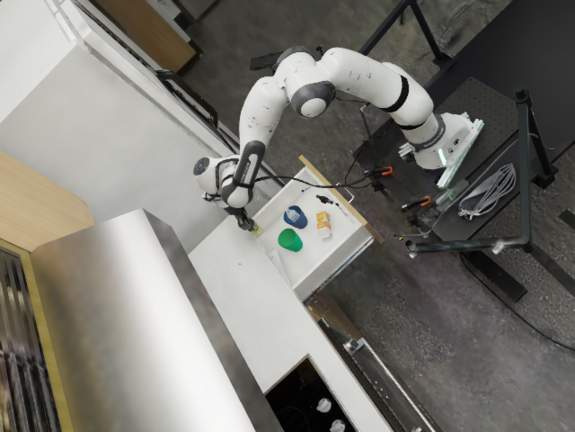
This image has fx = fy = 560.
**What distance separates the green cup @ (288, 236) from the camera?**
Approx. 2.13 m

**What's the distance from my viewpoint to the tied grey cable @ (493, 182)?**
Approx. 1.78 m

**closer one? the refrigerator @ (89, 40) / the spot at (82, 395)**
The spot at (82, 395)

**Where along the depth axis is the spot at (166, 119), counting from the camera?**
Approx. 1.87 m

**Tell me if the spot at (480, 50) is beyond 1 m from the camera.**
Yes

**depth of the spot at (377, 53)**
Approx. 3.41 m

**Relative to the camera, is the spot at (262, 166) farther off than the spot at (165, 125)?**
Yes

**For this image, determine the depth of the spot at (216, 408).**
Approx. 0.96 m

